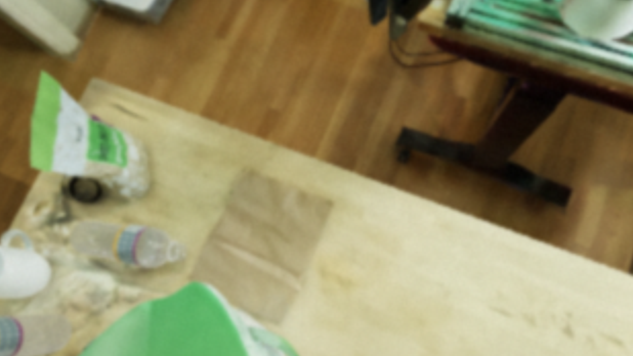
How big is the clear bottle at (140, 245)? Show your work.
Real span: about 18.2 cm
Endpoints: (72, 234), (186, 253)
Apparent span = sqrt((186 - 72)^2 + (253 - 234)^2) = 116 px
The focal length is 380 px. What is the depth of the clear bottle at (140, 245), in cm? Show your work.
Depth = focal length * real span / apparent span = 380 * 18.2 / 116 = 59.6 cm
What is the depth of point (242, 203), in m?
0.637
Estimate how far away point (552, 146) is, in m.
1.465
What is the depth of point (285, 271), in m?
0.600
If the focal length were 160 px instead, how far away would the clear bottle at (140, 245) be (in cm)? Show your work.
Depth = focal length * real span / apparent span = 160 * 18.2 / 116 = 25.1 cm
